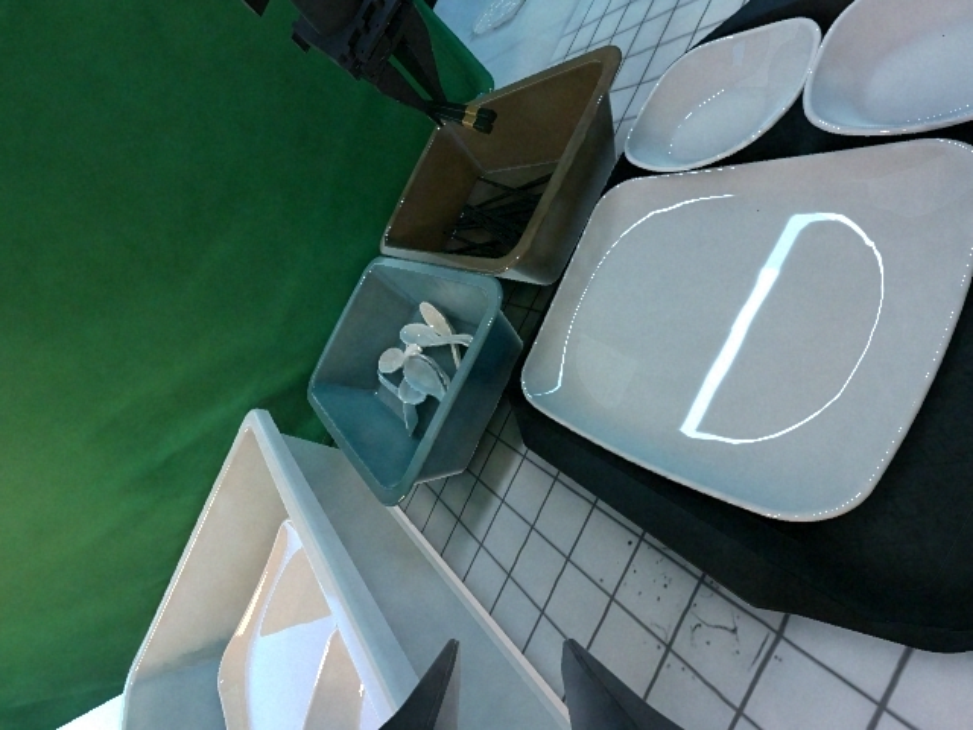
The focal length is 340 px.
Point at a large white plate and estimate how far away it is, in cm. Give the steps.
Location: (789, 329)
Endpoints: (679, 483), (827, 152)
Span in pixels = sqrt((827 - 679)^2 + (483 - 152)^2) = 363 px
Physical span: about 23.9 cm
Depth = focal length * physical span / span in pixels = 340 * 23.9 / 363 = 22.4 cm
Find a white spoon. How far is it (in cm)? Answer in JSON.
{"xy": [386, 367], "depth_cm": 51.4}
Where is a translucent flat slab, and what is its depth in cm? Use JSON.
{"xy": [494, 14], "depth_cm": 70.1}
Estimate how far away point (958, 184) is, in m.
0.179
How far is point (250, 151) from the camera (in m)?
0.415
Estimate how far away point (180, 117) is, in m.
0.372
